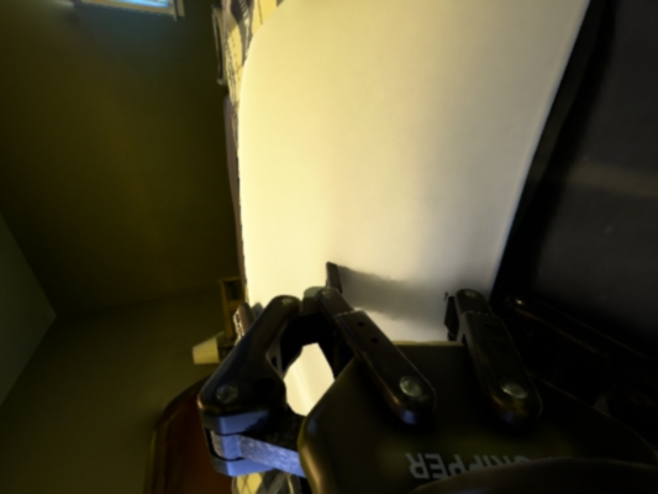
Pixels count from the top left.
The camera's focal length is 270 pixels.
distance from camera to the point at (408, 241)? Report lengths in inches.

5.1

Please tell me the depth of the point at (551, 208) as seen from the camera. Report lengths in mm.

121

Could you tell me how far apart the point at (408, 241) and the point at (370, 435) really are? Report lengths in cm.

8.5

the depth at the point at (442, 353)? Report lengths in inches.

3.6

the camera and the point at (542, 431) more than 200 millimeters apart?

No.

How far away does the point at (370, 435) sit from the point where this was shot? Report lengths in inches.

2.5

